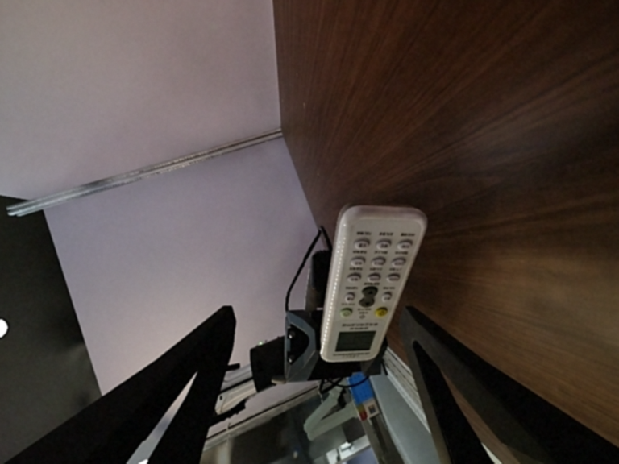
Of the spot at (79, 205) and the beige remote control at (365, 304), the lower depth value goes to the beige remote control at (365, 304).
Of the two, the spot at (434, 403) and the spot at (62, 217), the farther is the spot at (62, 217).
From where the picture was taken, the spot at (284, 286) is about 30.3in away.
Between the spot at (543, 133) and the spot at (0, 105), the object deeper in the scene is the spot at (0, 105).
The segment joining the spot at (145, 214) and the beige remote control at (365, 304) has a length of 36.2in.
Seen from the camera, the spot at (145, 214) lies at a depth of 28.9in.
